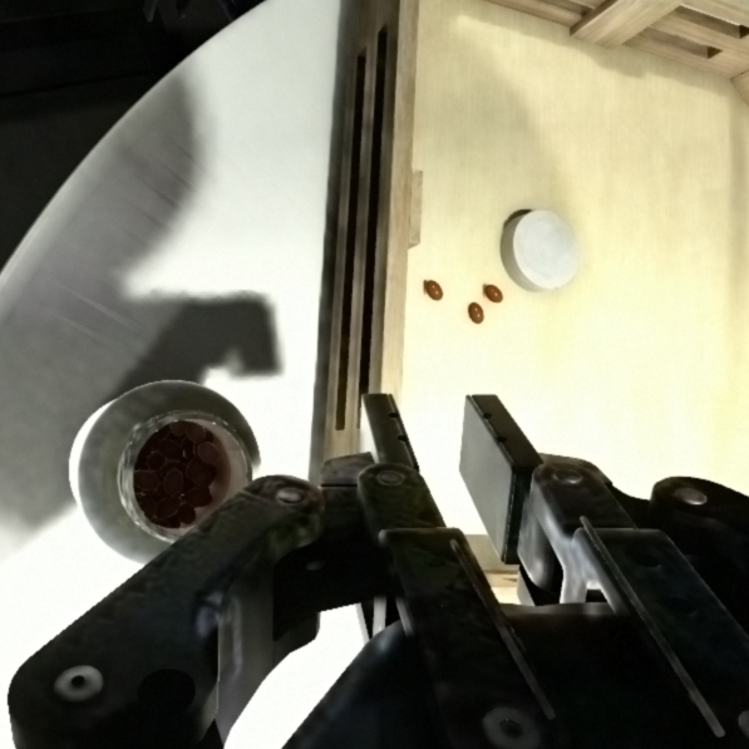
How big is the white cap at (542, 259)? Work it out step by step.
Actual span ≈ 3.9 cm
Edges: (527, 213), (552, 289)
Span in the image = sqrt((552 - 527)^2 + (289 - 213)^2) = 80 px
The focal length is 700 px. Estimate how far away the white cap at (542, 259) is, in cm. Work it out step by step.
Distance from the camera = focal length * actual span / span in the image = 700 * 3.9 / 80 = 34.1 cm
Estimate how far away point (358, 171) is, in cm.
31.4
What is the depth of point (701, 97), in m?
0.41
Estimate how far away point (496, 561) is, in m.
0.32
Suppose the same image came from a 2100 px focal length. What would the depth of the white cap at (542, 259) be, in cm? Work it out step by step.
Distance from the camera = focal length * actual span / span in the image = 2100 * 3.9 / 80 = 102.4 cm
